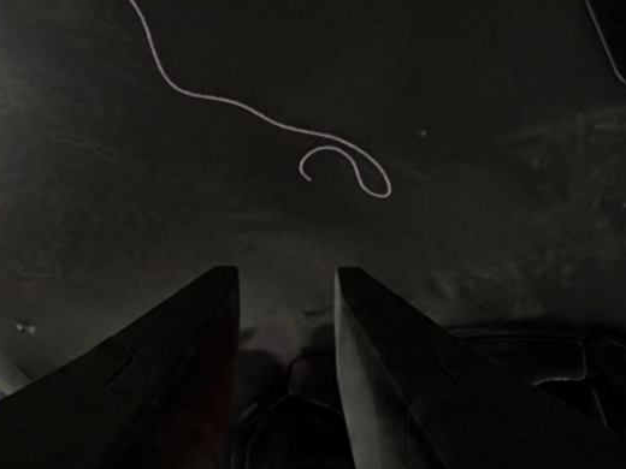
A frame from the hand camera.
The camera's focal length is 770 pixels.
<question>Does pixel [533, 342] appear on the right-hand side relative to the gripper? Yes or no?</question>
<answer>yes</answer>
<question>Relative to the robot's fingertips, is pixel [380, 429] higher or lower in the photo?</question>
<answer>Lower.</answer>
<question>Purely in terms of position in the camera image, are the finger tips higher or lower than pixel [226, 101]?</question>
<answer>Lower.</answer>
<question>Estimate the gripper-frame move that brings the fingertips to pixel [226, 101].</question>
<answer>25 mm left, 34 mm down, 162 mm forward.</answer>
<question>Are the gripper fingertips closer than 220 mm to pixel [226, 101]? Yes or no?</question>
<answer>yes</answer>
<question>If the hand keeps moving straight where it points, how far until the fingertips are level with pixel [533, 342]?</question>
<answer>183 mm forward.</answer>
